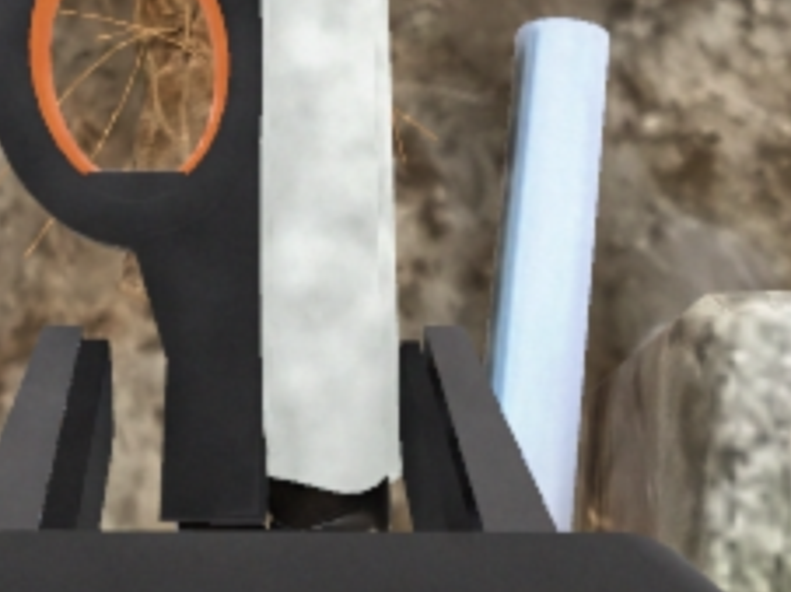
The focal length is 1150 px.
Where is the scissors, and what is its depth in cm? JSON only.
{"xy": [246, 331], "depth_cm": 11.8}
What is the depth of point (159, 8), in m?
0.231
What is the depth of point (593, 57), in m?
0.232
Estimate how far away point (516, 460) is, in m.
0.100
